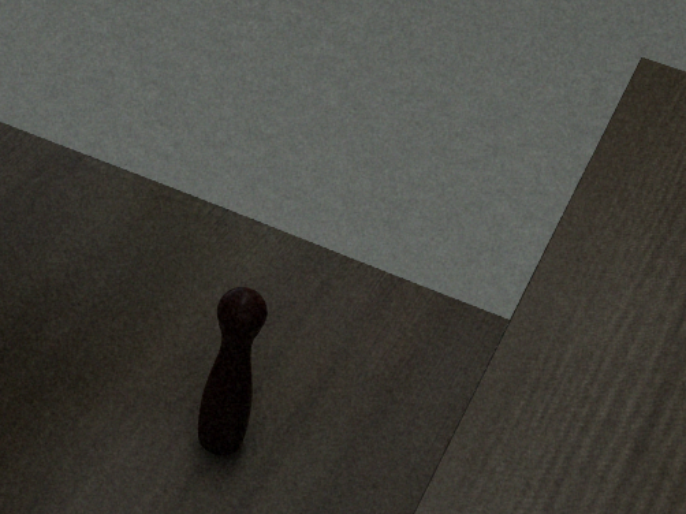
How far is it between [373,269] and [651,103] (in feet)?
0.537

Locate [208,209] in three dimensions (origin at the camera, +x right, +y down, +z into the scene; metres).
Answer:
(-0.060, -0.021, 0.714)

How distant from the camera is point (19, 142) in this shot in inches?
28.71

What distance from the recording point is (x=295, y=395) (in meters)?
0.627

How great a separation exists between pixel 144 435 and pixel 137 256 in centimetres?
10.8

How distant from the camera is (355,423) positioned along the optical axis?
2.037 ft

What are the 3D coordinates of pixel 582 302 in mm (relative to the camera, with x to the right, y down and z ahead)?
(72, 14, 483)

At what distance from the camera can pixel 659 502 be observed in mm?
420

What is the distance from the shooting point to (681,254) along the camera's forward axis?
0.511 meters

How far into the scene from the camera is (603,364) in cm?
46.1

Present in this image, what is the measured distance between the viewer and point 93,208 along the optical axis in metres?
0.700

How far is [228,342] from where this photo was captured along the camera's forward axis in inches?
22.16

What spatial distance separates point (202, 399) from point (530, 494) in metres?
0.196

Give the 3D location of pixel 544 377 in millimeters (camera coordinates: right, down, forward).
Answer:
(57, 34, 452)

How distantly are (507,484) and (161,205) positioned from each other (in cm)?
33.0

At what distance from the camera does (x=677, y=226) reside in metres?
0.524
